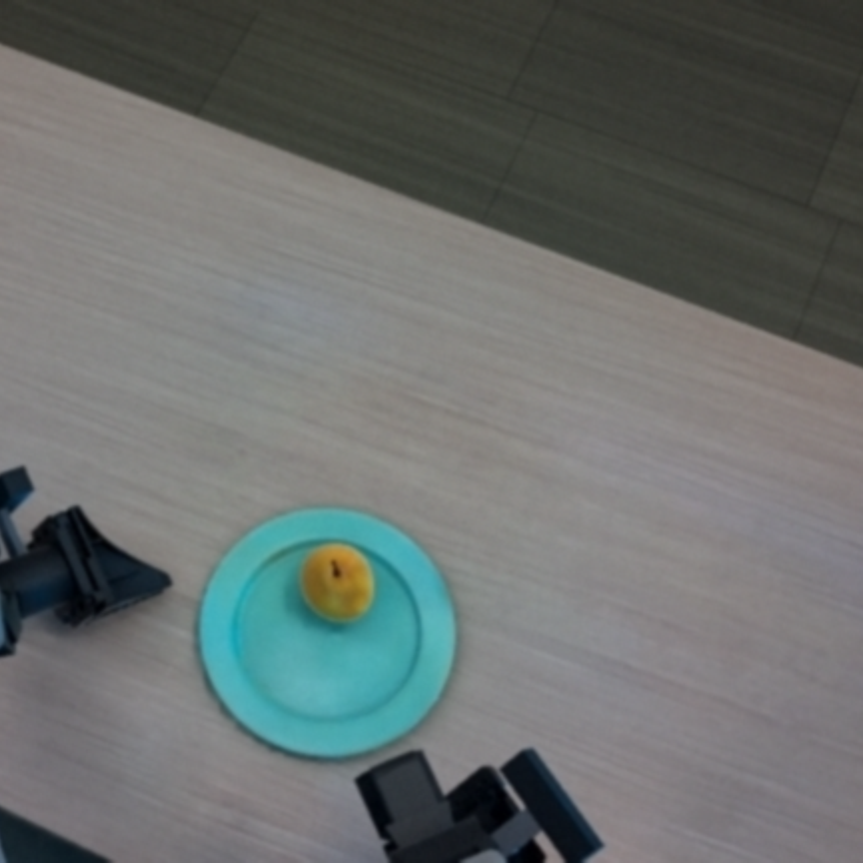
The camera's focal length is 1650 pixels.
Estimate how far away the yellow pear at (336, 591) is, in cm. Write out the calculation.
Physical size: about 7.2 cm
Endpoints: (336, 543), (336, 621)
Apparent size = 621 - 543 = 78 px
Depth = focal length * physical size / apparent size = 1650 * 7.2 / 78 = 152.3 cm
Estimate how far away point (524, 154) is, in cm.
260.6
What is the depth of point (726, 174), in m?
2.58
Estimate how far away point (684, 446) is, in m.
1.64
